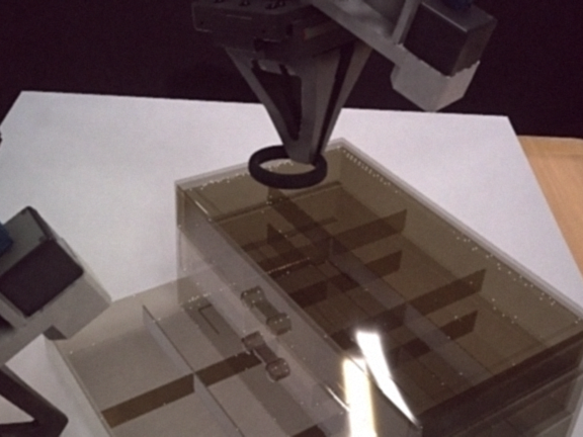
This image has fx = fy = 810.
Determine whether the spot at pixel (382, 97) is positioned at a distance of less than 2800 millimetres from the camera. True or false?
true
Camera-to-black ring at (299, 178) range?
approx. 450 millimetres
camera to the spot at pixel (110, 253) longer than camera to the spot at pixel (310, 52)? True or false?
true
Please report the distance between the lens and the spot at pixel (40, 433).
approx. 410 millimetres
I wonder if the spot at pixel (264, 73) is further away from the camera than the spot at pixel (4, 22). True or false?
false
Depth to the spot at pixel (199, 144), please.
approx. 755 millimetres
